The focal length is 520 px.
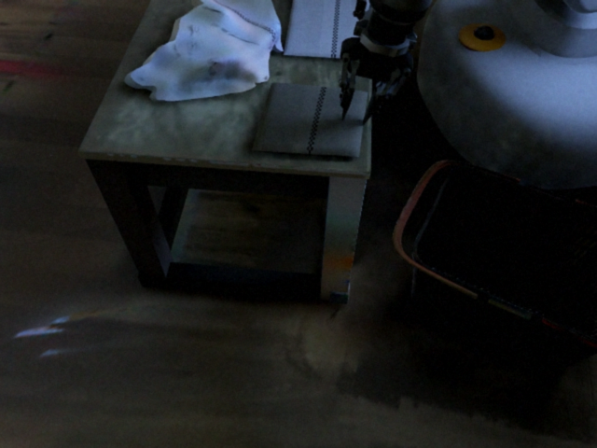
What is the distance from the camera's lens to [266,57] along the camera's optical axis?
819 mm

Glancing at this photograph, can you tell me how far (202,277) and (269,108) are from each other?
38.9 centimetres

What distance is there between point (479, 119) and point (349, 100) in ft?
1.469

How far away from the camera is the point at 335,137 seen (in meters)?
0.713

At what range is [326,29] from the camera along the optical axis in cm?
87.7

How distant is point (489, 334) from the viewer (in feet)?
3.056

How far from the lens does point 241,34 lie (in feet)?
2.622

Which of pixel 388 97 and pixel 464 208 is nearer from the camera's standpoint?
pixel 388 97

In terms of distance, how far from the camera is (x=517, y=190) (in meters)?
0.961

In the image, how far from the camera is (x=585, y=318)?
3.118 ft

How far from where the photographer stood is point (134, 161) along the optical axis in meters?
0.724

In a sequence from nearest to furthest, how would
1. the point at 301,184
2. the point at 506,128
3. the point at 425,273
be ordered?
1. the point at 301,184
2. the point at 425,273
3. the point at 506,128

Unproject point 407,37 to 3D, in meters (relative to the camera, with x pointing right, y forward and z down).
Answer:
(0.130, 0.620, -0.223)

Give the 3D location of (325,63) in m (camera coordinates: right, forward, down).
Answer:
(0.043, 0.838, -0.261)

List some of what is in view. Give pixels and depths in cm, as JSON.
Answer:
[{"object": "dark basket", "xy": [508, 296], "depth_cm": 100.9}, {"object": "crumpled white towel", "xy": [199, 43], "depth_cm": 77.9}, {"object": "folded towel", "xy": [297, 116], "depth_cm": 74.1}]

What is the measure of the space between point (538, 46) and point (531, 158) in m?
0.222

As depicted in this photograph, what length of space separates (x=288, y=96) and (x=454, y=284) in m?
0.393

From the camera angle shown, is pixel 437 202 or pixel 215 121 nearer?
pixel 215 121
